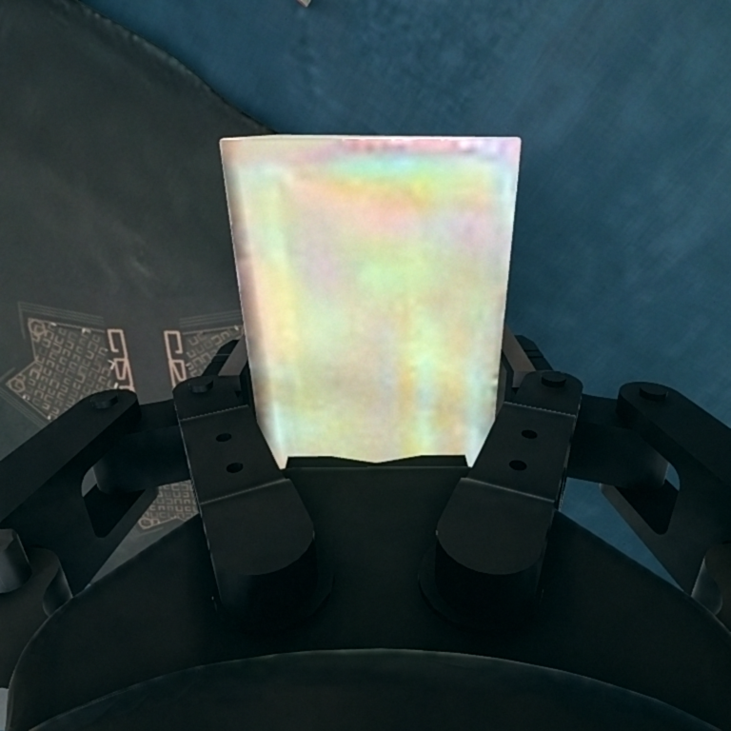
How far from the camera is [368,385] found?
0.124m

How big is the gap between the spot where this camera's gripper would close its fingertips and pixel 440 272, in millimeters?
47

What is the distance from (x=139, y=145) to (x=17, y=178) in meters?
0.053

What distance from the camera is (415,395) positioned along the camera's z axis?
125 mm

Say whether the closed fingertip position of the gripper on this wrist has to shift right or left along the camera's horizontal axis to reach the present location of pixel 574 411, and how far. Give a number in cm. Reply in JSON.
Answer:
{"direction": "right", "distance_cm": 3.6}

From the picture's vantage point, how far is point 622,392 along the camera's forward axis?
0.346 feet

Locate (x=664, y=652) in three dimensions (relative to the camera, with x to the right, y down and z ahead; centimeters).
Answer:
(3.2, 3.1, 5.6)

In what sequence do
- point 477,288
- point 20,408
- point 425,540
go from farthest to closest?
point 20,408 > point 477,288 > point 425,540

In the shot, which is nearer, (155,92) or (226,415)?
(226,415)

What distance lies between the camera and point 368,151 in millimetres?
102

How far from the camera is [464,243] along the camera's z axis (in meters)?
0.109

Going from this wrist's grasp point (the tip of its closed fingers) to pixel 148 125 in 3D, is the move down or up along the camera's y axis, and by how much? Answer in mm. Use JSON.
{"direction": "up", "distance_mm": 89}

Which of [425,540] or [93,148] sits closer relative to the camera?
[425,540]

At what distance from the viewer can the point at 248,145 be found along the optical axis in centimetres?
10.2

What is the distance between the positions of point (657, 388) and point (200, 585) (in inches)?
3.54

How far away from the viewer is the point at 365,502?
0.079 meters

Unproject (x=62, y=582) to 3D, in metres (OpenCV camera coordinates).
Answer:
(-0.045, 0.032, 0.078)

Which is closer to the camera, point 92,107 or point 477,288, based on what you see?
point 477,288

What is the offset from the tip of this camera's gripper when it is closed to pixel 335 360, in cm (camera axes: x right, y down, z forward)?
(-1.0, 0.2, -3.3)

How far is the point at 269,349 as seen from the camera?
12.1 cm

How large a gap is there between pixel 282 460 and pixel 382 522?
6.3 cm

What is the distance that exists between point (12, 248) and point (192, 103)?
101 mm

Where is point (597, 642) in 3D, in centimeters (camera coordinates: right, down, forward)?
(2.5, 3.0, 5.7)

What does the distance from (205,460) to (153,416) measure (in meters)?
0.038

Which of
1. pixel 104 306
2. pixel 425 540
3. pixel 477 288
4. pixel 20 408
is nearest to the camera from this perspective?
pixel 425 540

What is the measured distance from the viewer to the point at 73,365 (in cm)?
24.7
